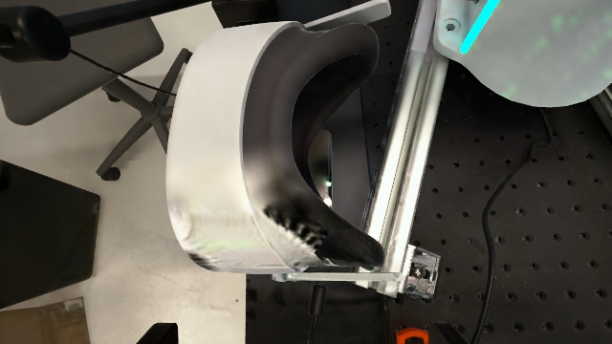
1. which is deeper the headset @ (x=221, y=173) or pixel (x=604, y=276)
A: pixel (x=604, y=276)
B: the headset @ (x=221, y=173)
A
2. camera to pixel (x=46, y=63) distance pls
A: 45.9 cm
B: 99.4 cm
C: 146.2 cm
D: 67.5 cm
D
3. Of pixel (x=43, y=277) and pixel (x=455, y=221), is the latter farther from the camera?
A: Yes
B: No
B
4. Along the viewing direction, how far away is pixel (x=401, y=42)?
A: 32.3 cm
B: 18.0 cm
A
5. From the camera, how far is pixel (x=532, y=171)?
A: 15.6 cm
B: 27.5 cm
B
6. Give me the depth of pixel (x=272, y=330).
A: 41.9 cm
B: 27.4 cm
B
